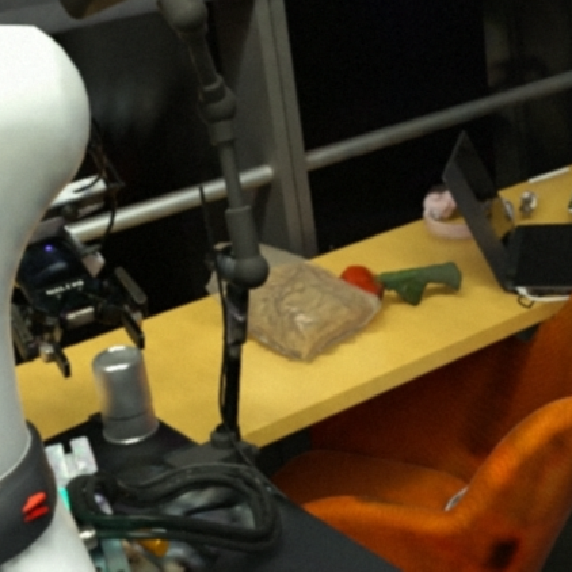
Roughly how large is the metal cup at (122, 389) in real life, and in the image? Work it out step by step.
Actual span ≈ 9.7 cm
Endpoints: (114, 347), (133, 443)
Apparent span = √((133 - 114)² + (443 - 347)²) = 98 px
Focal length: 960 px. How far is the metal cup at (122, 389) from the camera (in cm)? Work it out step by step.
Depth = focal length · actual span / apparent span = 960 · 9.7 / 98 = 95.0 cm
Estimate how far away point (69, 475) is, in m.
0.820
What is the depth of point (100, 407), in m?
0.963
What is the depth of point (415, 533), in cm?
115.0
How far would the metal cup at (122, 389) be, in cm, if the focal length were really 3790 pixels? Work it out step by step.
Depth = focal length · actual span / apparent span = 3790 · 9.7 / 98 = 375.1 cm
